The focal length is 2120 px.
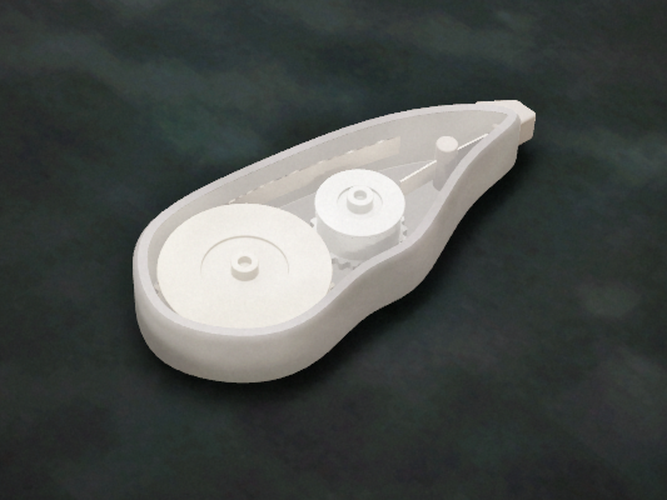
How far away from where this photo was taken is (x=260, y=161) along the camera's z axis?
410mm

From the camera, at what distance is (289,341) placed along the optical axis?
384mm

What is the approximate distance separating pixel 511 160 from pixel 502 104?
12mm

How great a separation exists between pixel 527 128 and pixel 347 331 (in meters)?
0.06

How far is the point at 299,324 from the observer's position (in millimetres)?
384

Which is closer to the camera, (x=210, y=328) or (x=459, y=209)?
(x=210, y=328)

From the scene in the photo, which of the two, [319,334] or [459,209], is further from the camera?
[459,209]

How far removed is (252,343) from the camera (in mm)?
382

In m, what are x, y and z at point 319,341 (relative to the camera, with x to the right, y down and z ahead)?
(-0.003, 0.017, 0.391)

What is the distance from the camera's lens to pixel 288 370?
1.282 feet

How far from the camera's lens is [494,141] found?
416 millimetres

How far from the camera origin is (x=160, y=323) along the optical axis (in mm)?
385

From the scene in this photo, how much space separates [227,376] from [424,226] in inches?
1.86

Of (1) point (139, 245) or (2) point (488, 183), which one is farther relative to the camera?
(2) point (488, 183)

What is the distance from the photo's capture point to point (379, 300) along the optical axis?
40.1cm

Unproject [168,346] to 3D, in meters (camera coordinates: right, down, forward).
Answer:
(-0.030, 0.018, 0.388)
